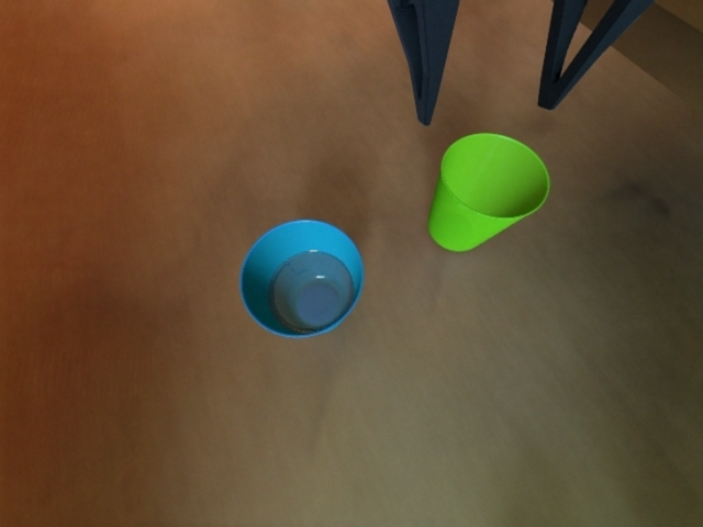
Depth estimate for the green plastic cup located at (476,203), please. In centimeters, please. Answer: 26.1 centimeters.
Is the surface at (472,68) nearer to the point the photo was taken from than the blue plastic cup located at (298,279)? (Y/N) Answer: N.
Which of the two, the surface at (674,198) or the surface at (180,397), is further from the camera? Answer: The surface at (674,198).
